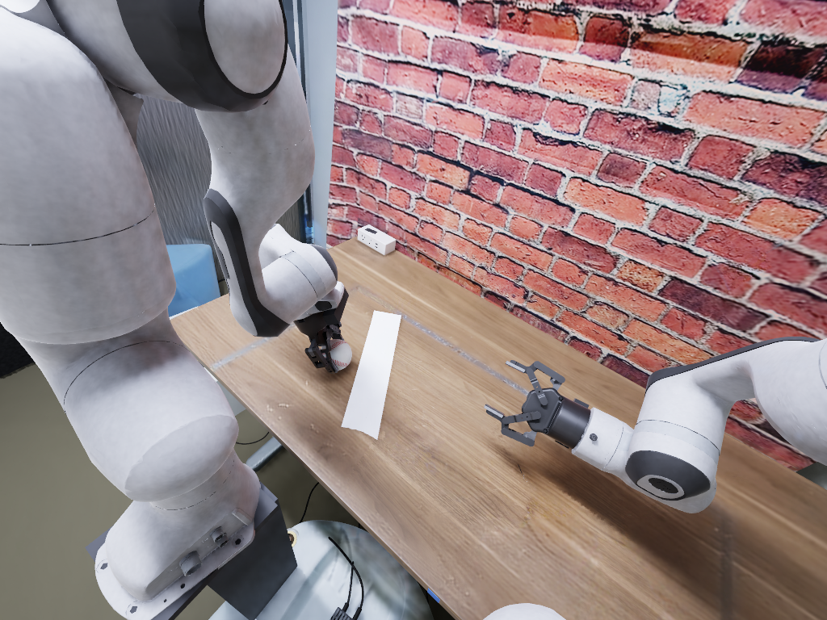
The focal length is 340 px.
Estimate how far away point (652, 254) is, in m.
0.774
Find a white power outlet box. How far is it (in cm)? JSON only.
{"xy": [388, 245], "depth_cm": 120.7}
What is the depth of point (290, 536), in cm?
94.9
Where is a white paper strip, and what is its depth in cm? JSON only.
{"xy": [387, 328], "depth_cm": 94.8}
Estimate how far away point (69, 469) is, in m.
1.333
